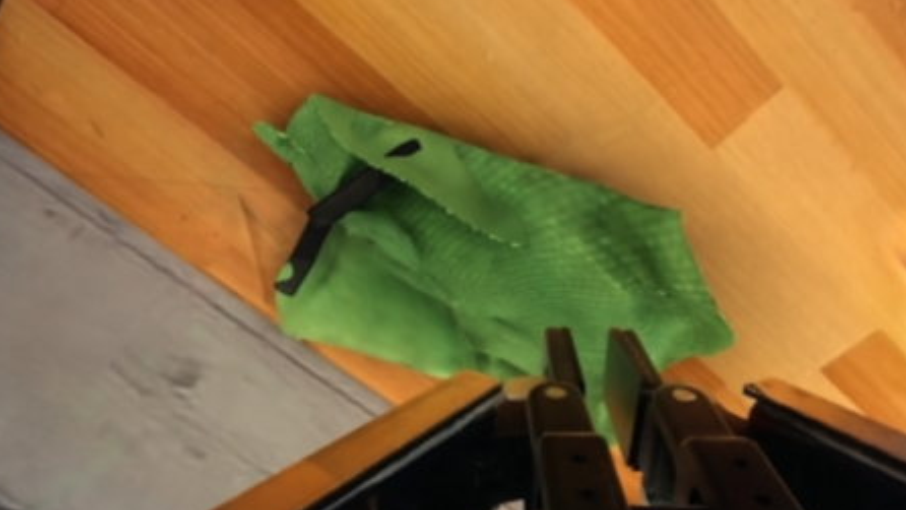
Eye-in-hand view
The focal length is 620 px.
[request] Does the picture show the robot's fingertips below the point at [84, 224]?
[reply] yes
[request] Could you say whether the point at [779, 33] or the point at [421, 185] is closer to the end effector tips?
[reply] the point at [421, 185]
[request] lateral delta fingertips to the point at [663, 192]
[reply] right 37 millimeters
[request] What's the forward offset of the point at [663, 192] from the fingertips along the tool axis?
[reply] 70 millimeters
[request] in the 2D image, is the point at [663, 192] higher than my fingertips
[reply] yes
